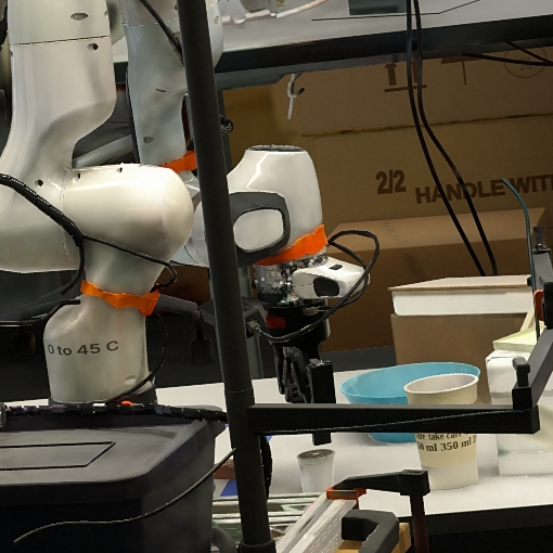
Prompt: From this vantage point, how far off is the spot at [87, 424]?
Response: 3.34 m

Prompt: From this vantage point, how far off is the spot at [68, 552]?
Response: 3.10 m

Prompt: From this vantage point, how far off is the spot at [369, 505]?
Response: 3.71 m

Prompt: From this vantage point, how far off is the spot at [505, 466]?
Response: 3.76 m

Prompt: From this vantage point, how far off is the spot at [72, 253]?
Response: 3.45 m

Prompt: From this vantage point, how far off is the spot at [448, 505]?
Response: 3.67 m

